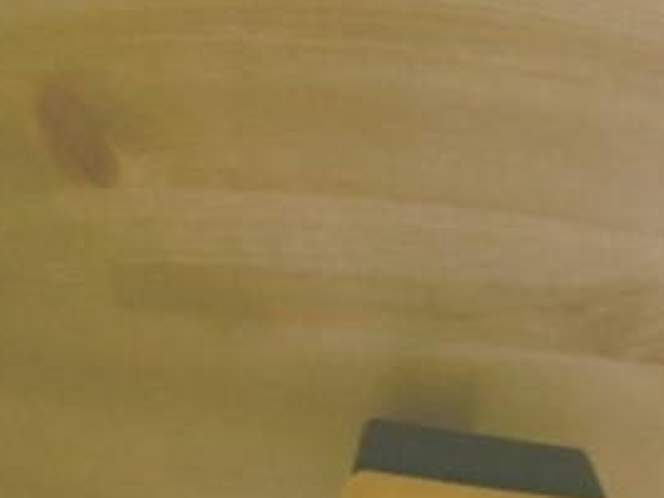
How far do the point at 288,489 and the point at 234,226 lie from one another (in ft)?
0.360

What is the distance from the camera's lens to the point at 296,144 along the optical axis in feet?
0.643

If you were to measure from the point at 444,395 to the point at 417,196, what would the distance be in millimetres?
74

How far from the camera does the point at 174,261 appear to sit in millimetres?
212

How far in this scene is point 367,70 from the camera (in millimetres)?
187

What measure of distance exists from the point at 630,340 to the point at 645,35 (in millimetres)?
111

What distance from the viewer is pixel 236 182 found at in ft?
0.663

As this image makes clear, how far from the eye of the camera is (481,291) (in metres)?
0.194

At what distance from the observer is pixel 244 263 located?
20.8 cm

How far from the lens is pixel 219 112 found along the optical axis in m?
0.198

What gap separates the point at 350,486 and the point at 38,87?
19.3cm

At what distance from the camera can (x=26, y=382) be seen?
9.37 inches

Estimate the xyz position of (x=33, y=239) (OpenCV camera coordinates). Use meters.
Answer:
(-0.125, -0.010, 0.222)

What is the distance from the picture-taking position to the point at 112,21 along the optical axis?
0.652 feet

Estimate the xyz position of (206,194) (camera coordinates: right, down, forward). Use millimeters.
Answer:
(-45, -21, 205)

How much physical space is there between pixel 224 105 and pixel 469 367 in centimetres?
12.9

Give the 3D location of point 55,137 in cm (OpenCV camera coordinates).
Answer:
(-11.0, -4.9, 21.1)
